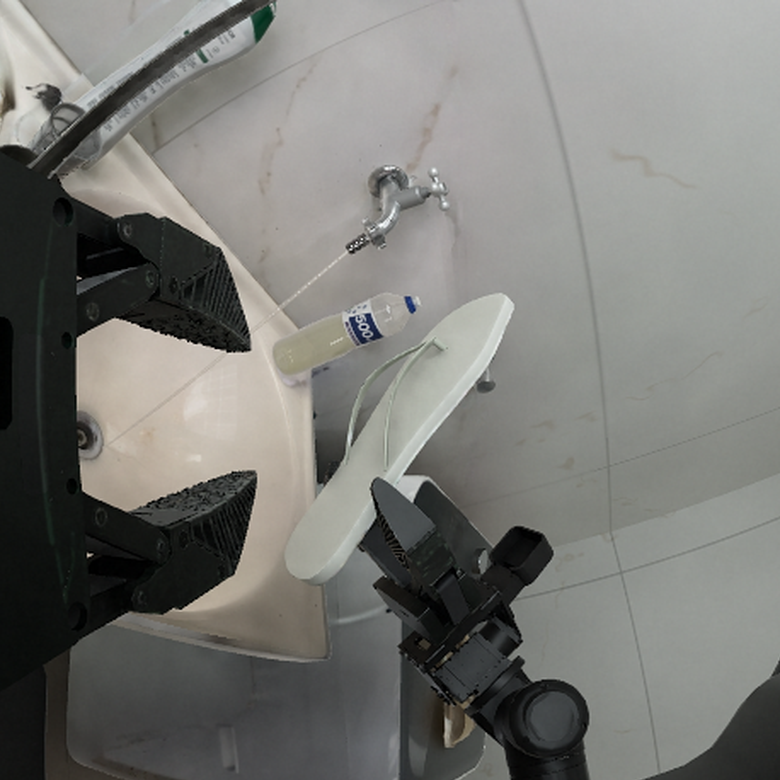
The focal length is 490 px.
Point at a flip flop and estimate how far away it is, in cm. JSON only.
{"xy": [348, 521], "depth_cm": 32.1}
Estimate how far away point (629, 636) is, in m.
1.556
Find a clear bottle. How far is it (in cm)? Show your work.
Location: (344, 339)
Opposite edges: (274, 362), (406, 305)
Span in pixels = √((406 − 274)² + (362 − 305)²) = 144 px
Real span ≈ 20.5 cm
Depth = focal length × real span ÷ span in pixels = 490 × 20.5 ÷ 144 = 69.8 cm
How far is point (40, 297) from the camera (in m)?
0.061
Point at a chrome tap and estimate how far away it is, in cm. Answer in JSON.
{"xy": [395, 186], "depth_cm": 53.1}
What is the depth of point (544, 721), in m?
0.347
